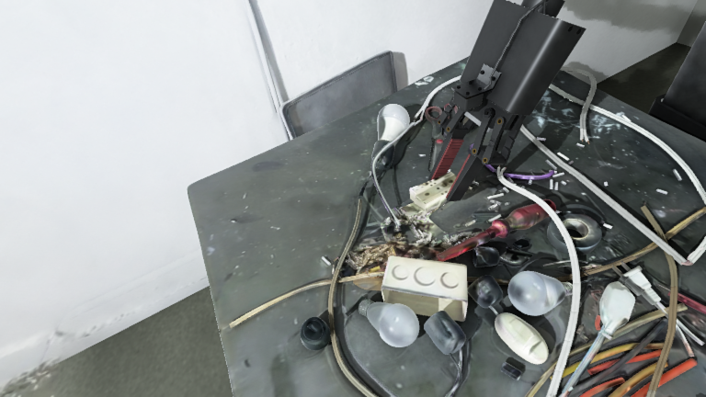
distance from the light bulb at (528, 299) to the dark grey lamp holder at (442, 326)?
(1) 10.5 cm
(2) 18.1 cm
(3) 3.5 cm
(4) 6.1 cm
1

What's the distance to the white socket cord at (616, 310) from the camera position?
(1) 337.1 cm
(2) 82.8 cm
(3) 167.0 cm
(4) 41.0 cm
4

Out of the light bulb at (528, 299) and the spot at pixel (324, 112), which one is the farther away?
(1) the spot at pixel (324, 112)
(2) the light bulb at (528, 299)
1

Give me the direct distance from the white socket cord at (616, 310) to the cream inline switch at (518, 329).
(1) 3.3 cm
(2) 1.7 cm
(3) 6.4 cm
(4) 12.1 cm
4

